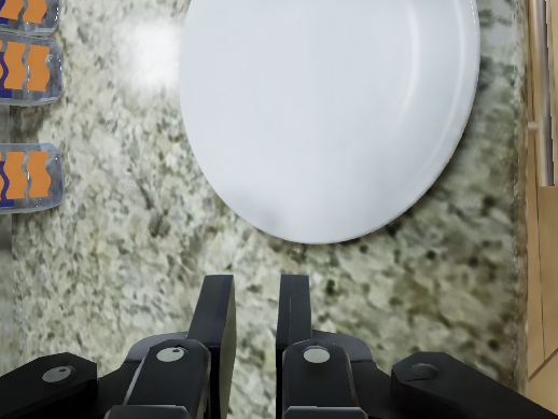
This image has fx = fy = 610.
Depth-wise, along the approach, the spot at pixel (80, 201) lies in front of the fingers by 38.3cm.
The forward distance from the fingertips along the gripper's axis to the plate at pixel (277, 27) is 26.1cm.
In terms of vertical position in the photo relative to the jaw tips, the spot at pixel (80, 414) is further down.
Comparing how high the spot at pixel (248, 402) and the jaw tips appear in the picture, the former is lower.
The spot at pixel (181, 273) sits 32.2cm from the gripper's fingertips.
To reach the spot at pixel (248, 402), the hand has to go left.
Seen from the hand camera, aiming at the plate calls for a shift up.
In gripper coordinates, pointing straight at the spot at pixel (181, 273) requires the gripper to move down.
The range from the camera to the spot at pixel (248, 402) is 42.2cm.
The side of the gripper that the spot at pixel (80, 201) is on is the left.
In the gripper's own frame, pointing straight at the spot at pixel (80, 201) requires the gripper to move down.
